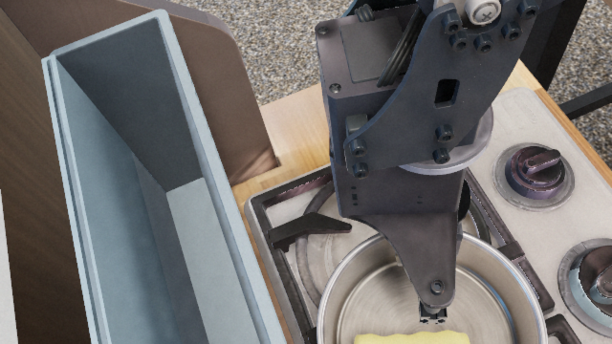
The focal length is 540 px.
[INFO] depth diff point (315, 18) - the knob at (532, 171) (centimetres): 85.0
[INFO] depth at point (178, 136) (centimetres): 29.1
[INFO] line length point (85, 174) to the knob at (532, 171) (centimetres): 25.1
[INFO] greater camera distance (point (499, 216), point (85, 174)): point (499, 216)
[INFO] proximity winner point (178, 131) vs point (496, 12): point (496, 12)
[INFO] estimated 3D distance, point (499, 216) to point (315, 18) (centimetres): 93.0
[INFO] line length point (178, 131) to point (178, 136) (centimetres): 0.4
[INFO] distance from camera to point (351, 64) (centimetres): 14.7
